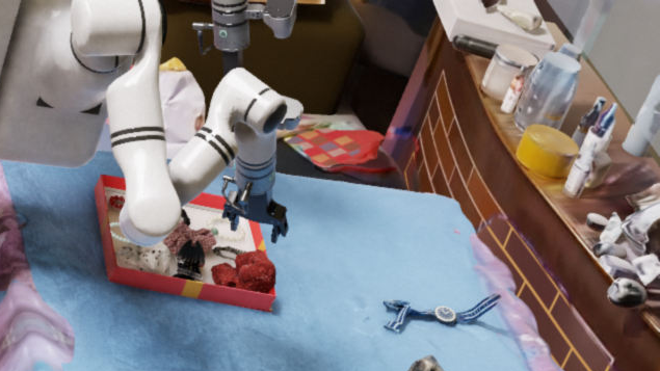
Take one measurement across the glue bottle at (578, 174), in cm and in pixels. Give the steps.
True span: about 11.3 cm
Endpoints: (568, 195), (595, 141)
Span in pixels = sqrt((595 - 568)^2 + (195 - 141)^2) = 60 px
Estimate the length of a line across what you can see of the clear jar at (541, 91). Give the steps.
True span: about 9.5 cm
Endpoints: (525, 85), (571, 104)
Span in pixels = sqrt((571 - 525)^2 + (104 - 85)^2) = 50 px
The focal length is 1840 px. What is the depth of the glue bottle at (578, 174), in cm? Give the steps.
Distance = focal length * true span / span in pixels = 1840 * 11.3 / 60 = 346.5 cm
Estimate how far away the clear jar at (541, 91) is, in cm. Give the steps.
Distance = focal length * true span / span in pixels = 1840 * 9.5 / 50 = 349.6 cm
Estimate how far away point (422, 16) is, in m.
4.07
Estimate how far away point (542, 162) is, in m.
3.39
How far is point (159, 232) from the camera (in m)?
2.31
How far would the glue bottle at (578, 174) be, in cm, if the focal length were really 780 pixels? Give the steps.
Distance = focal length * true span / span in pixels = 780 * 11.3 / 60 = 146.9 cm
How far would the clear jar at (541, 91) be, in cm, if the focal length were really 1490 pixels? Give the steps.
Distance = focal length * true span / span in pixels = 1490 * 9.5 / 50 = 283.1 cm
